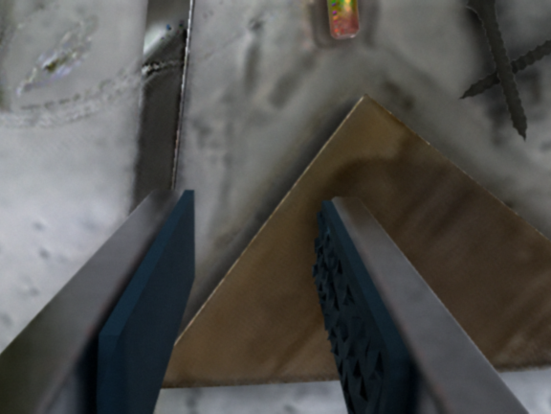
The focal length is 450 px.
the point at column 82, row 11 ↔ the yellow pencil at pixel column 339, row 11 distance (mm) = 73
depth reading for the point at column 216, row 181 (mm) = 131
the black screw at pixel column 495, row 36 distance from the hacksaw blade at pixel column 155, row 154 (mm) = 94
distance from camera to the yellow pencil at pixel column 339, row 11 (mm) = 116
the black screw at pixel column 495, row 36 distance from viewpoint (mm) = 115
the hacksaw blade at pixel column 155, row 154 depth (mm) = 129
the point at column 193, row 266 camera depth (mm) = 96
